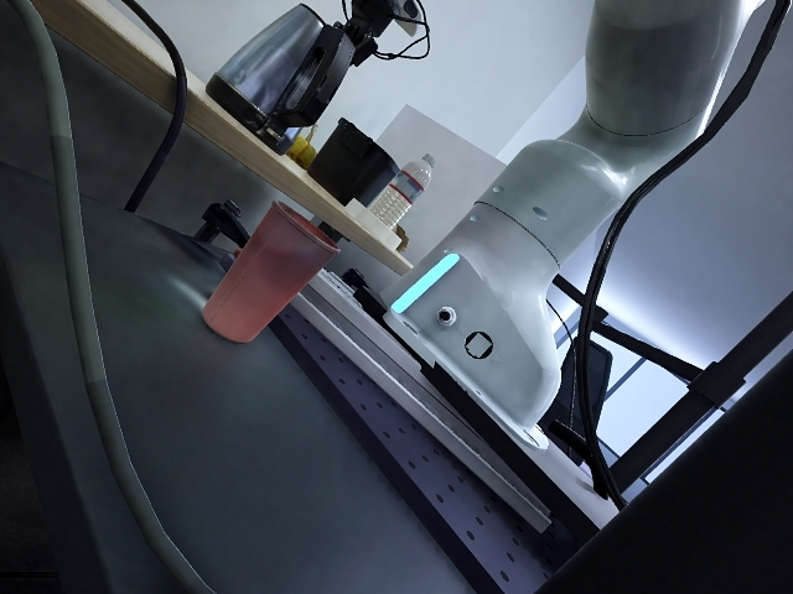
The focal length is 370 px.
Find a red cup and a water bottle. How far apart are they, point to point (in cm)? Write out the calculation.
Red cup: pixel (285, 258), depth ≈ 22.1 cm
Water bottle: pixel (399, 198), depth ≈ 72.6 cm
Offset in the image plane ≈ 18.5 cm
Depth offset = 72.6 − 22.1 = 50.5 cm
Distance = √(offset in the image plane² + depth offset²) = √(18.5² + 50.5²) = 53.8 cm
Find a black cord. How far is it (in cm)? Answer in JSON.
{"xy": [135, 196], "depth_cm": 33.6}
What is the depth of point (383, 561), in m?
0.171
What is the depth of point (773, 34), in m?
0.297
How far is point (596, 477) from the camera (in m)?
0.318
